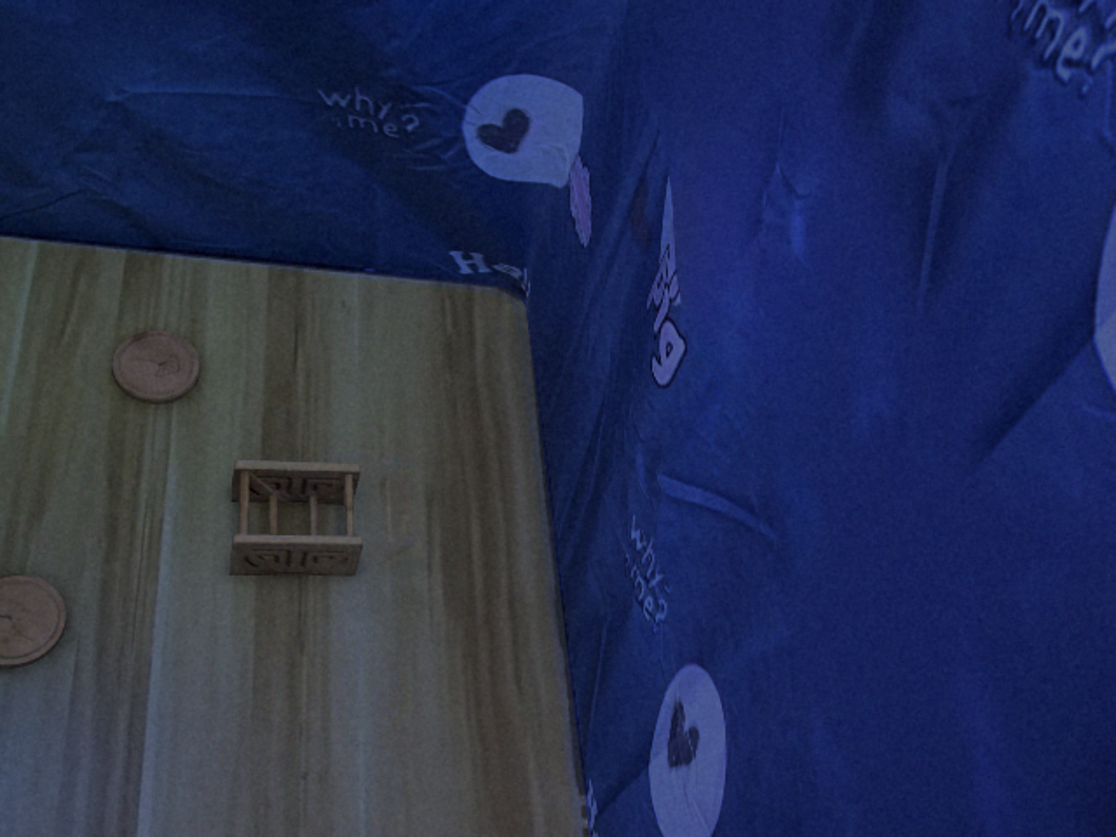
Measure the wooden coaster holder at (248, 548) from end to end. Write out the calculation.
Real span ≈ 9.6 cm
Edges: (239, 517), (353, 517)
Span in pixels = 353 - 239 = 114 px
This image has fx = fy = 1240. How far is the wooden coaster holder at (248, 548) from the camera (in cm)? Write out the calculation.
Depth = focal length * real span / span in pixels = 1240 * 9.6 / 114 = 104.4 cm
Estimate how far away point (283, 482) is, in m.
1.09
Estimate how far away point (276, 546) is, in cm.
103.5
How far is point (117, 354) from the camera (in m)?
1.15
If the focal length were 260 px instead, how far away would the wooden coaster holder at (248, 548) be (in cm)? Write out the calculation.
Depth = focal length * real span / span in pixels = 260 * 9.6 / 114 = 21.9 cm
